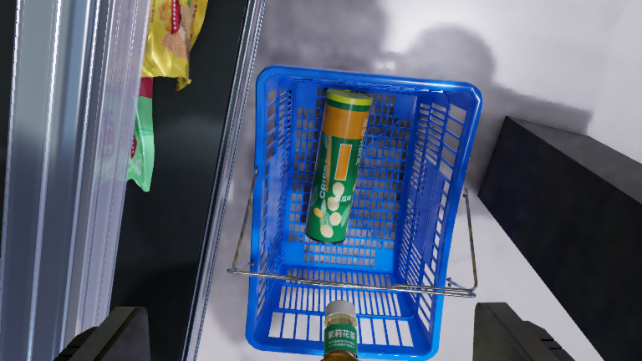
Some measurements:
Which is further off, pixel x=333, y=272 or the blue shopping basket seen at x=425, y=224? pixel x=333, y=272
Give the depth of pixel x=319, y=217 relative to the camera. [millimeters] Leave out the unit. 853
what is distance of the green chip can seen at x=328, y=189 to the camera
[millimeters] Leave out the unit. 836
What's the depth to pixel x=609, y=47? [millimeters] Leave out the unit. 841
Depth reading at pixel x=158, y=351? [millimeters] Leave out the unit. 779
